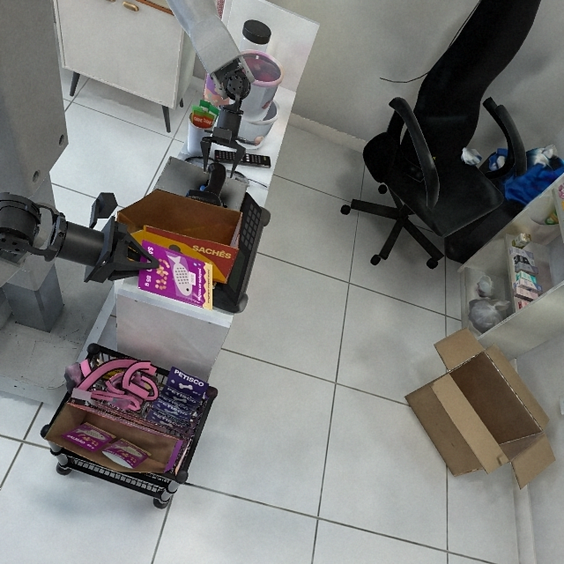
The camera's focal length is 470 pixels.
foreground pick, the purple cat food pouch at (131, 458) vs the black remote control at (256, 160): purple cat food pouch
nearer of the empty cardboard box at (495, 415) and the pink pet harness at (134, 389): pink pet harness
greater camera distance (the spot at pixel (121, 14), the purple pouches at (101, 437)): spot at pixel (121, 14)
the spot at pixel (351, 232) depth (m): 2.67
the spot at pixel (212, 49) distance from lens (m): 1.12
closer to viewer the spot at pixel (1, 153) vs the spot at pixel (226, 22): spot at pixel (1, 153)
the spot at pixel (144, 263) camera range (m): 0.76
